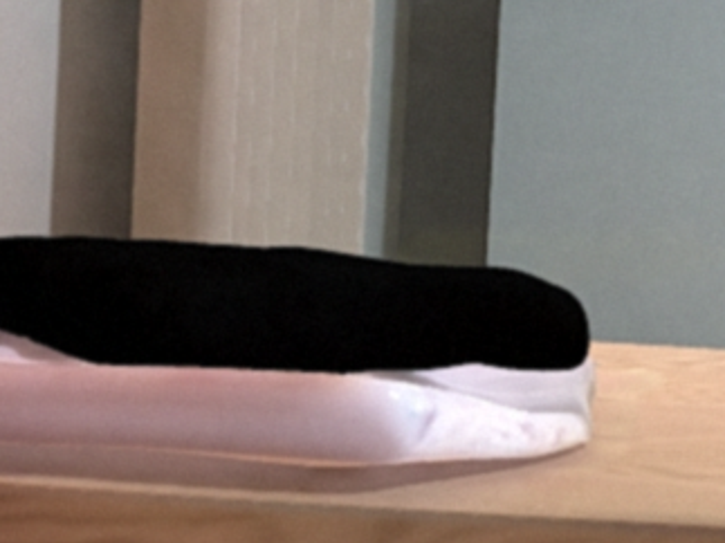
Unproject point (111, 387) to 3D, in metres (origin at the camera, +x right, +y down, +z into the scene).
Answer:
(-0.089, 0.041, 0.666)

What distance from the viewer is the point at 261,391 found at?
65.6 cm

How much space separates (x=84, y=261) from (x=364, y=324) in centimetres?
12.7

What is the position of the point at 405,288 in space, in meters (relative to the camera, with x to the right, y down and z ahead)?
(0.017, 0.007, 0.740)

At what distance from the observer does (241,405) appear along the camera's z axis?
656mm

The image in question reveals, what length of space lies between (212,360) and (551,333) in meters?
0.15

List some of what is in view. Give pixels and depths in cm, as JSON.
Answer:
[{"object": "folded black cloth", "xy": [313, 308], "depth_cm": 72.2}]

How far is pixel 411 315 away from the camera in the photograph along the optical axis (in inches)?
29.10

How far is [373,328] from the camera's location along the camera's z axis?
73.4cm

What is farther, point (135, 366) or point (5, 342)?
point (5, 342)

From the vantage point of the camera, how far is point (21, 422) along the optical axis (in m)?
0.68

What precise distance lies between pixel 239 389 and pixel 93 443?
6.0 cm

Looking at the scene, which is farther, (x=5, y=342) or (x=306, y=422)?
(x=5, y=342)

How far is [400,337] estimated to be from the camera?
0.74 m

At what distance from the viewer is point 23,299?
771mm

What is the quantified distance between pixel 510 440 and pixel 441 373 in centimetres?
25.2

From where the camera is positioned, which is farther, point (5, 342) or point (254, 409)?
point (5, 342)

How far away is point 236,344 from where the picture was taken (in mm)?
708
